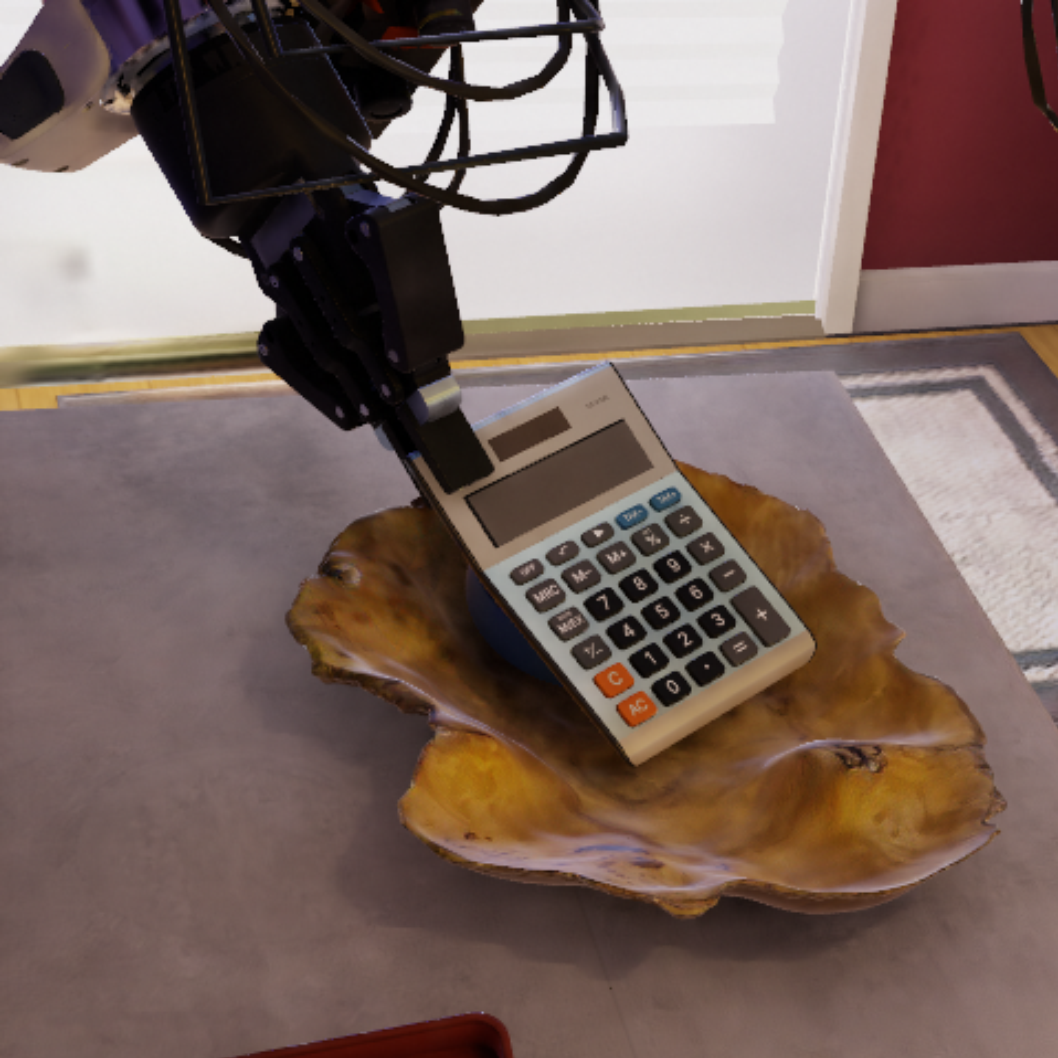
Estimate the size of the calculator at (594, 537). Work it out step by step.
True span ≈ 14.4 cm
Edges: (500, 410), (724, 712)
Span in the image = √((724 − 500)² + (712 − 410)²) = 376 px
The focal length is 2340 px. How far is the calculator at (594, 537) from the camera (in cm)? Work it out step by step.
Depth = focal length × true span / span in the image = 2340 × 14.4 / 376 = 89.6 cm
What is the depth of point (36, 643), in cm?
93.4
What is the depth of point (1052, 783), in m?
0.95
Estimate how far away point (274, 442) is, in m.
1.07
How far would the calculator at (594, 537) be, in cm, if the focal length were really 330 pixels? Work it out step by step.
Depth = focal length × true span / span in the image = 330 × 14.4 / 376 = 12.6 cm
